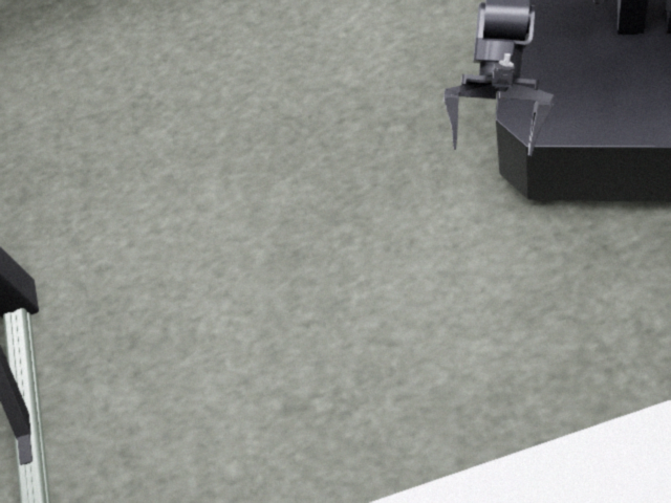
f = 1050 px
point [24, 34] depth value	2.69 m
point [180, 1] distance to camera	2.65 m
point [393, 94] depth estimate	2.41 m
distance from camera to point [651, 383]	2.01 m
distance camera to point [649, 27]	2.08 m
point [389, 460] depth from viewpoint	2.03 m
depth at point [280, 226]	2.31 m
